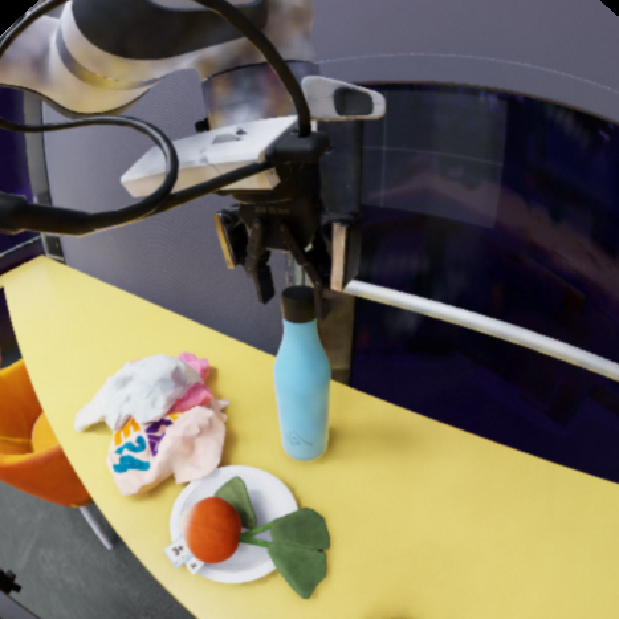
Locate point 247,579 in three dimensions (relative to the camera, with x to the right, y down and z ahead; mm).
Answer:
(-74, 298, 241)

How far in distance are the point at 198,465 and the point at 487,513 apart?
420 millimetres

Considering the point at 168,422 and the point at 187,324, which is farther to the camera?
the point at 187,324

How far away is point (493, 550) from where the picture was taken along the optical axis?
0.252 m

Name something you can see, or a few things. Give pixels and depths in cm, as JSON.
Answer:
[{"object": "pale pink printed cloth", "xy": [133, 450], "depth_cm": 38.9}, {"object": "white cloth", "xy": [131, 385], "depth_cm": 43.1}, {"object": "light blue bottle", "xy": [293, 378], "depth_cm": 33.1}]

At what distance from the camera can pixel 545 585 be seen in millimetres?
184

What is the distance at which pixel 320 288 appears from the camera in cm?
26.3

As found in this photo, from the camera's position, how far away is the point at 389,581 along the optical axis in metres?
0.244

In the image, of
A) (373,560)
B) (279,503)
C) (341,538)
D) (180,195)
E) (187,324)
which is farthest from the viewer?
(187,324)

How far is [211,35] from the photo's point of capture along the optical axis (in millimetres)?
109

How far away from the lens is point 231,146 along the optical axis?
0.417ft

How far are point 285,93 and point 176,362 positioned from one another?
1.340ft

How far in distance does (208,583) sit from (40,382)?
67.2cm

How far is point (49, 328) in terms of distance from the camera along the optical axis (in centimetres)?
80.6

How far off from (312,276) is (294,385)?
13.5cm

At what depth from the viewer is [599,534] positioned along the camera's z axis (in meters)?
0.212

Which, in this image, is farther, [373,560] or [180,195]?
[373,560]

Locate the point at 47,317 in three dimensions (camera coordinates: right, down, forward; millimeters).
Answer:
(-1016, -5, 882)
